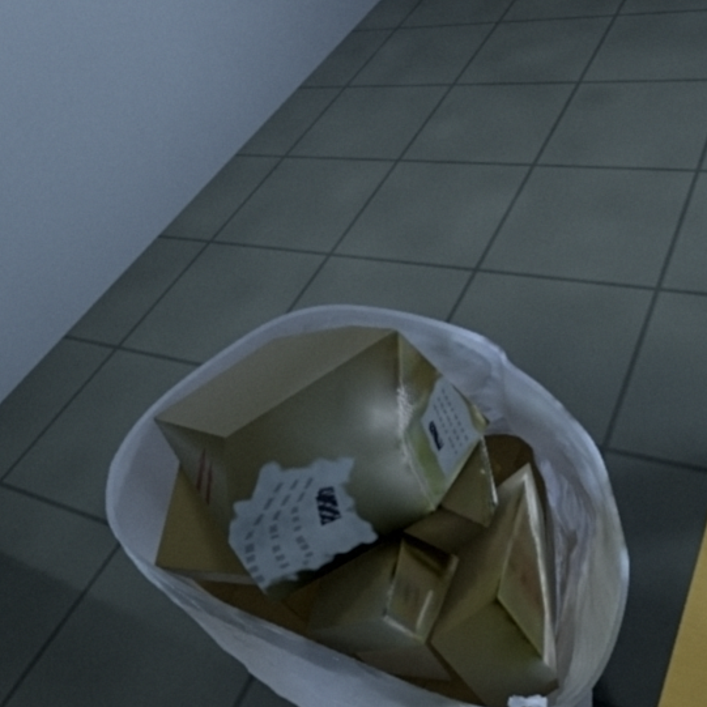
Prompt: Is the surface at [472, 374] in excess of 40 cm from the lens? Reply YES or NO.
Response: YES

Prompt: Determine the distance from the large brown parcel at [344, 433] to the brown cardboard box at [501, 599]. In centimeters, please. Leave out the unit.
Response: 22.0

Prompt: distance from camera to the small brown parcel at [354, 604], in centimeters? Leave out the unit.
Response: 63.6

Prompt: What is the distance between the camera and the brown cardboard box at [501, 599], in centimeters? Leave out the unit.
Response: 57.6

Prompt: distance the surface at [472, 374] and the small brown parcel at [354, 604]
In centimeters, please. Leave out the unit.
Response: 30.5

